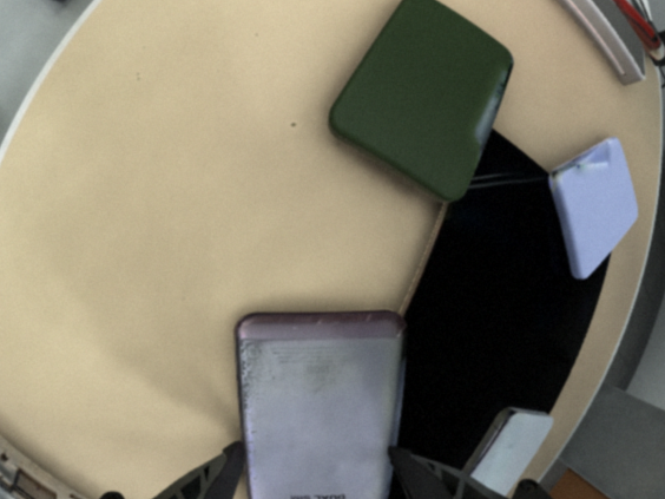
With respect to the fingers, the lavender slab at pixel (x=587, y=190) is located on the right.
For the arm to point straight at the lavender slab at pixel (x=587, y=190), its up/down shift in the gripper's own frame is 12.5 centimetres up.
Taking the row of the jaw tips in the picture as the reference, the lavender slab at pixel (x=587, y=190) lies above it.
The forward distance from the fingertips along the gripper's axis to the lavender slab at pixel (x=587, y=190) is 0.9 centimetres.
